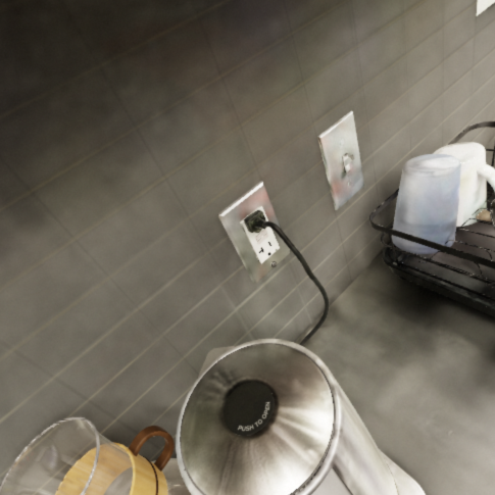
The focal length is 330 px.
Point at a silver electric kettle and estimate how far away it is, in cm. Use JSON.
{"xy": [249, 452], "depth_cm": 19.8}
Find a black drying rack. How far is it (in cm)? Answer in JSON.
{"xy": [443, 248], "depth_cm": 40.8}
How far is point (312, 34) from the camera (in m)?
0.36
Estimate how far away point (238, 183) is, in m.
0.36
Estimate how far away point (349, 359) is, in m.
0.48
